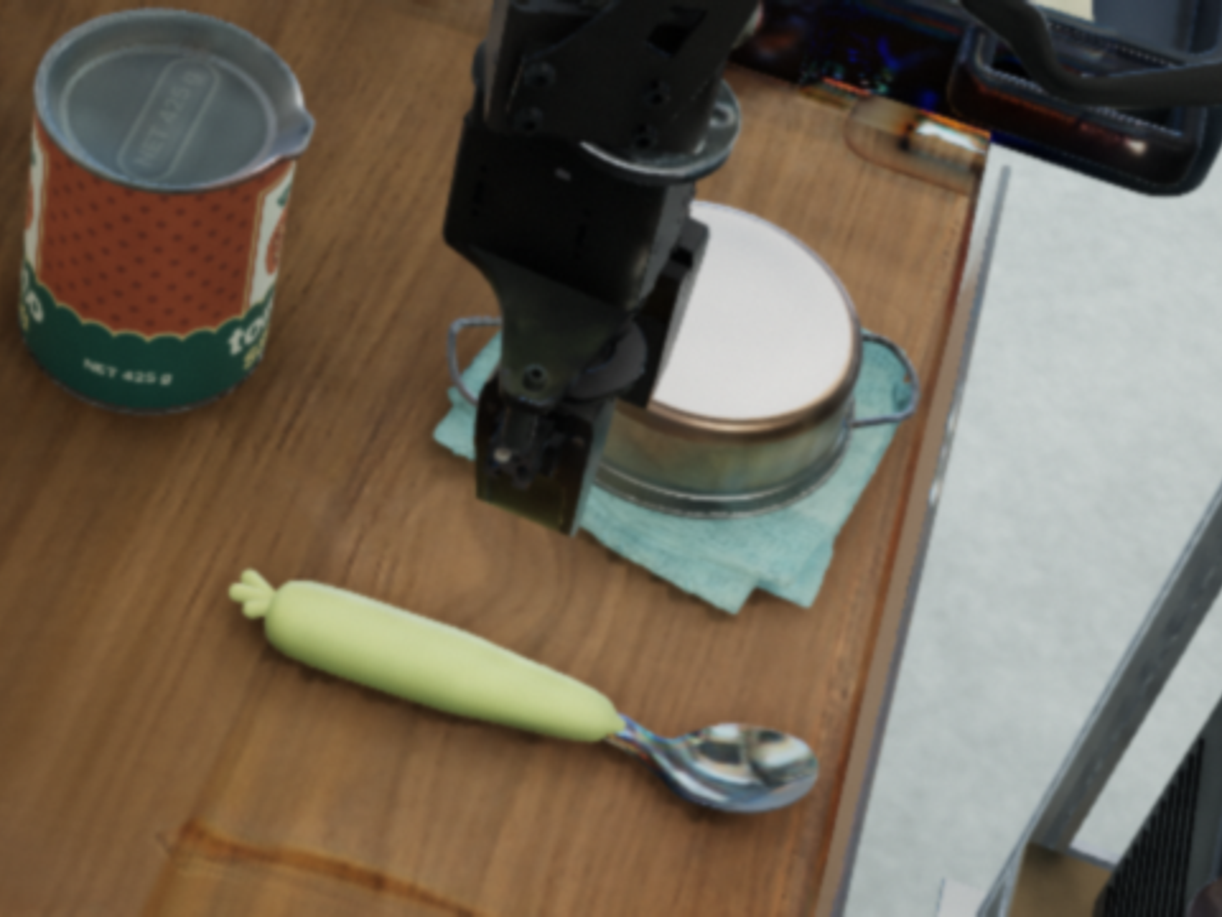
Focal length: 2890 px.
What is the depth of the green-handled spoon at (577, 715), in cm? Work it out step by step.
Real span ≈ 14.7 cm
Opposite edges: (244, 607), (809, 791)
Span in the image = √((809 - 244)² + (791 - 607)²) = 594 px
Distance from the camera = focal length · real span / span in the image = 2890 · 14.7 / 594 = 71.5 cm
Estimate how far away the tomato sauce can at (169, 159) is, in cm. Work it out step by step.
Real span ≈ 10.5 cm
Opposite edges: (152, 415), (179, 10)
Span in the image = √((179 - 152)² + (415 - 10)²) = 406 px
Distance from the camera = focal length · real span / span in the image = 2890 · 10.5 / 406 = 74.7 cm
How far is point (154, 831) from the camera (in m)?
0.68
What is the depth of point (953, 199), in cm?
89.4
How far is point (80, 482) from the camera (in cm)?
74.1
